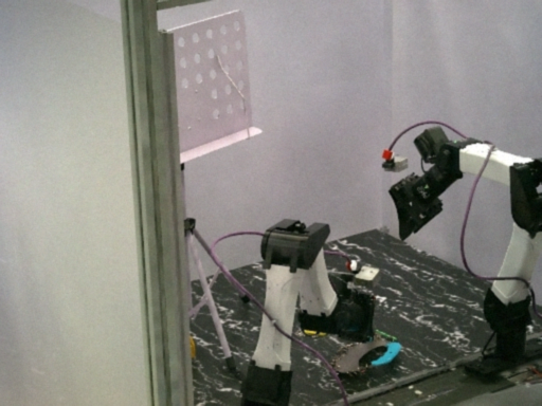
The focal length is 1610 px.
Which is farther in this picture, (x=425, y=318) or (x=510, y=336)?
(x=425, y=318)

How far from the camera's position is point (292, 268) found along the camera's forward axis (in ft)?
9.82

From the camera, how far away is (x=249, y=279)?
12.505 feet

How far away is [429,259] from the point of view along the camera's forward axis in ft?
12.77

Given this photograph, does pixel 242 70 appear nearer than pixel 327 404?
No

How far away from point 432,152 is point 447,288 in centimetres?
46.2

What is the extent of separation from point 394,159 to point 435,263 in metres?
0.47

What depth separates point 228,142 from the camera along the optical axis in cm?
340.4

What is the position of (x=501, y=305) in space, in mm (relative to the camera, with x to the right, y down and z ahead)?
(470, 209, 3278)

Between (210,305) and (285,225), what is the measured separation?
1.299 ft

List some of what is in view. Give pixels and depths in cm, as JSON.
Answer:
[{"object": "pale music stand", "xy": [192, 140], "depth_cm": 335.1}, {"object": "ring-edged oval disc", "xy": [349, 356], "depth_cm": 338.8}]

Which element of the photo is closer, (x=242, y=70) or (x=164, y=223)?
(x=164, y=223)

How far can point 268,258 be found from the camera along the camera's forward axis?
3012mm

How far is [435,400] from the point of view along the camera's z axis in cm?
321.3

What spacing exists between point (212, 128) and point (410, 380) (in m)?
0.67

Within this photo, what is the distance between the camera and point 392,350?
3.37 meters

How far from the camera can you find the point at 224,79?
340.3 cm

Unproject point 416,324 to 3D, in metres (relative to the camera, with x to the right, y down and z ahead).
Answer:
(0.322, 0.268, 3.549)
